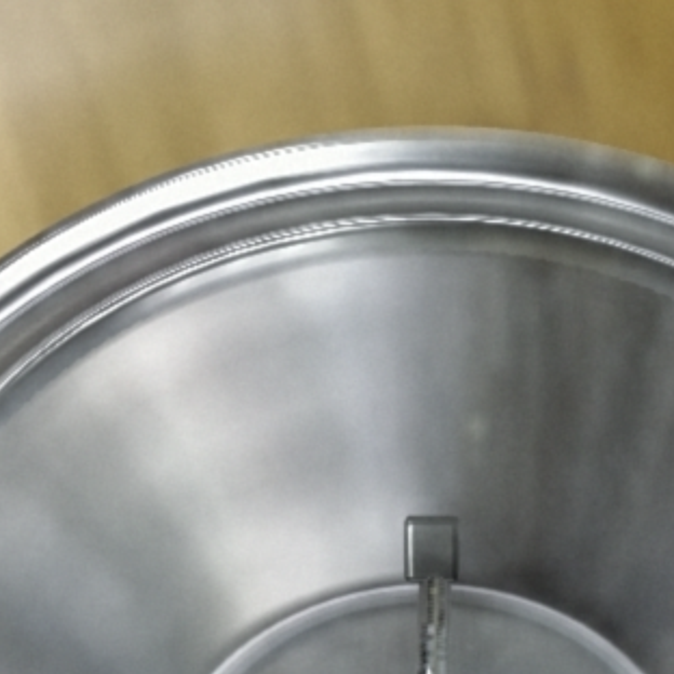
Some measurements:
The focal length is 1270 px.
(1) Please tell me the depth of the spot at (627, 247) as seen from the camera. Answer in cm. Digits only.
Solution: 10.3
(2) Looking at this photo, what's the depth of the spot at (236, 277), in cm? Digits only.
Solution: 10.5
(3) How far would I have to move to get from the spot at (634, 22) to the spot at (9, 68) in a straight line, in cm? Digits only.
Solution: 9.0
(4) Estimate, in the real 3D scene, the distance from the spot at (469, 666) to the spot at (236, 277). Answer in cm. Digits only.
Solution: 4.2
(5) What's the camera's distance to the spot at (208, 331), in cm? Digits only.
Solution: 10.6
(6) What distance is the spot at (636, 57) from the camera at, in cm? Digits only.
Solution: 17.9
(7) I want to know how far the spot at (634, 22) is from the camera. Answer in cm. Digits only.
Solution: 17.7
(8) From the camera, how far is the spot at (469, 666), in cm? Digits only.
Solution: 11.6
